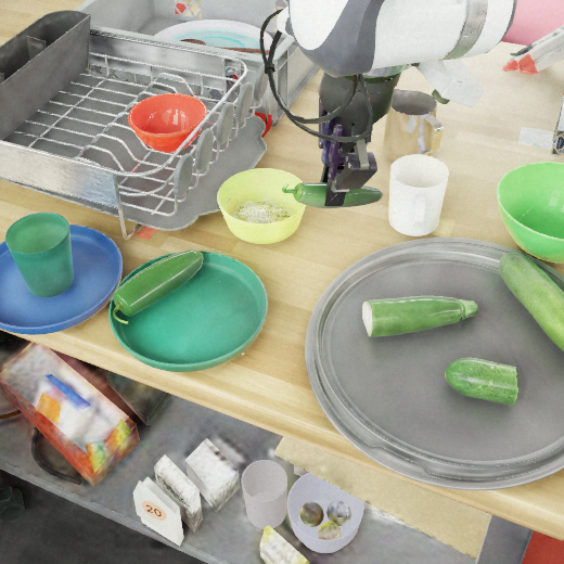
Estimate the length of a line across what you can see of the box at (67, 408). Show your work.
Real span ~ 12.8 cm
Endpoints: (42, 434), (91, 385)
Span in pixels = sqrt((91 - 42)**2 + (434 - 385)**2) = 69 px
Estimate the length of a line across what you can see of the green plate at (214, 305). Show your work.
Real span ~ 18.5 cm
Endpoints: (127, 352), (260, 280)
Span in pixels = sqrt((260 - 127)**2 + (352 - 280)**2) = 151 px
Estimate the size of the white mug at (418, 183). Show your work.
Real span ~ 10.6 cm
Endpoints: (415, 236), (420, 155)
Span in pixels = sqrt((420 - 415)**2 + (236 - 155)**2) = 81 px
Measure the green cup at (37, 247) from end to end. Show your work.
Real span ~ 10.3 cm
Endpoints: (35, 212), (42, 297)
Span in pixels = sqrt((42 - 35)**2 + (297 - 212)**2) = 85 px
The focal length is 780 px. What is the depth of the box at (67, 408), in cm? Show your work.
Distance = focal length * real span / span in pixels = 780 * 12.8 / 69 = 144.7 cm
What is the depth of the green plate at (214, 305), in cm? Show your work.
Distance = focal length * real span / span in pixels = 780 * 18.5 / 151 = 95.6 cm
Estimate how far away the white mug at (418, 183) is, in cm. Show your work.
Distance = focal length * real span / span in pixels = 780 * 10.6 / 81 = 102.1 cm
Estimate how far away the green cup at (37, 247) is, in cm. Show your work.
Distance = focal length * real span / span in pixels = 780 * 10.3 / 85 = 94.5 cm
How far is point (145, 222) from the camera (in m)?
1.027
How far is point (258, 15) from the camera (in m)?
1.450
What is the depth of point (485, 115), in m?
1.235
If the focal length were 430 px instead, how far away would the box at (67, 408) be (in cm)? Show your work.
Distance = focal length * real span / span in pixels = 430 * 12.8 / 69 = 79.8 cm
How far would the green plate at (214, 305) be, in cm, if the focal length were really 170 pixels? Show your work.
Distance = focal length * real span / span in pixels = 170 * 18.5 / 151 = 20.8 cm
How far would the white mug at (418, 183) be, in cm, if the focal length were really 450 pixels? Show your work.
Distance = focal length * real span / span in pixels = 450 * 10.6 / 81 = 58.9 cm
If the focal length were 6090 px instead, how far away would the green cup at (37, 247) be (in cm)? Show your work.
Distance = focal length * real span / span in pixels = 6090 * 10.3 / 85 = 738.0 cm
